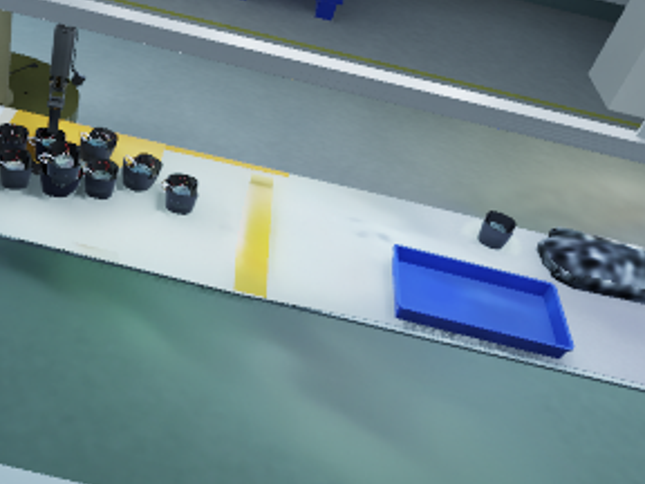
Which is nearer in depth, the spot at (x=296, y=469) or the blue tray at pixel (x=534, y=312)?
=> the spot at (x=296, y=469)
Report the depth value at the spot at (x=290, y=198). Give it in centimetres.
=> approximately 183 cm
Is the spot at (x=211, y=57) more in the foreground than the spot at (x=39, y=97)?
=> yes
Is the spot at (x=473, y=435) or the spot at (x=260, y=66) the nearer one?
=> the spot at (x=260, y=66)
